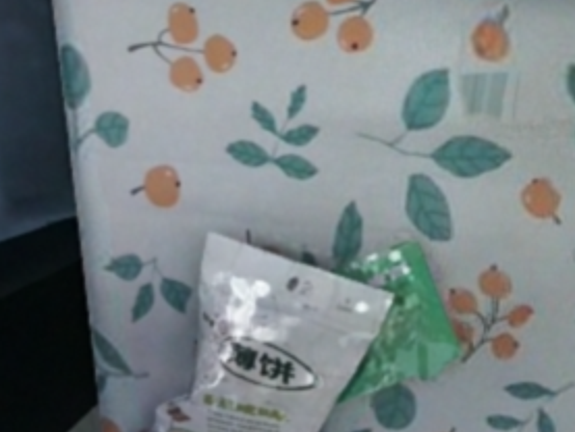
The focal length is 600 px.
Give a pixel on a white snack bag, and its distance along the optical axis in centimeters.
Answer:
[281, 320], 37.0 centimeters

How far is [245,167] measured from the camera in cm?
39.8

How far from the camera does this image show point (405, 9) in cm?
35.8

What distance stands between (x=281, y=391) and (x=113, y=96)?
0.686ft

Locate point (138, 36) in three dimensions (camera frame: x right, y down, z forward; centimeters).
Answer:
(-8.4, -10.7, 39.7)

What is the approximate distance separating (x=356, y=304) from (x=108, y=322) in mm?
175

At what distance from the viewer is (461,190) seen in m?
0.370

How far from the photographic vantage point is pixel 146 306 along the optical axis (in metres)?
0.432

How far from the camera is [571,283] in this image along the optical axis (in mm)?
365

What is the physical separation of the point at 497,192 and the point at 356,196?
0.091 m

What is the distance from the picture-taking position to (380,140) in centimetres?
37.6

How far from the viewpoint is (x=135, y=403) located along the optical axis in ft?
1.477

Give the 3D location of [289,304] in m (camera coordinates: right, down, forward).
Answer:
(0.004, 0.054, 0.370)

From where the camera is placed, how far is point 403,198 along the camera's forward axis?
1.245 ft

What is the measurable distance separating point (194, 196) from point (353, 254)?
0.108 meters
